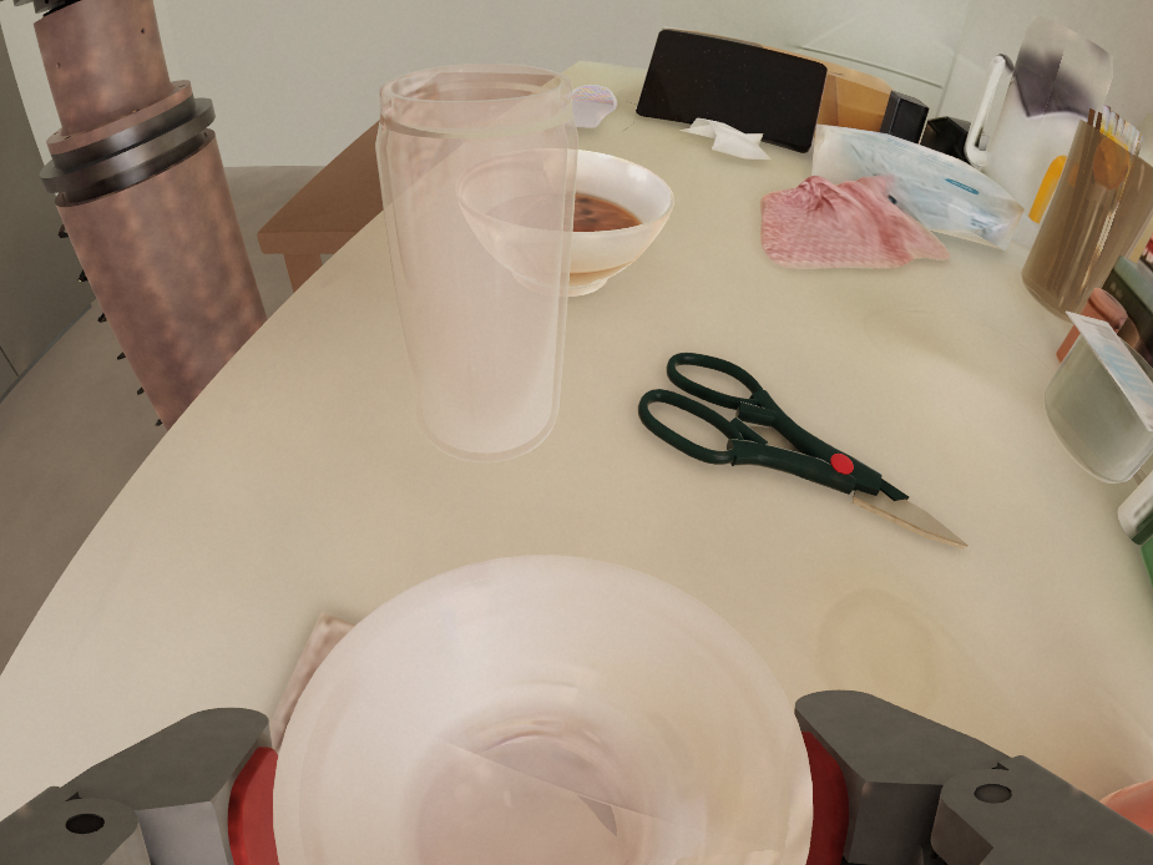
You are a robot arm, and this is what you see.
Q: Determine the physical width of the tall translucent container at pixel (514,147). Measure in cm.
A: Best guess: 7.3 centimetres.
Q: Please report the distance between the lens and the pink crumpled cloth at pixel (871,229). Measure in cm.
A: I'd say 47.2 centimetres.
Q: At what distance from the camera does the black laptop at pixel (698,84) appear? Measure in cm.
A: It's 66.9 centimetres away.
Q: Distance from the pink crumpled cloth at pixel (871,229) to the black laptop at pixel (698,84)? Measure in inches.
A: It's about 14.6 inches.
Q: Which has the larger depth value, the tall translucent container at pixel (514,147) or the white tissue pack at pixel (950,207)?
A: The white tissue pack sits farther back.
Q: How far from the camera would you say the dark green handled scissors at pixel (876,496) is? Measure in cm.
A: Looks like 27.6 centimetres.
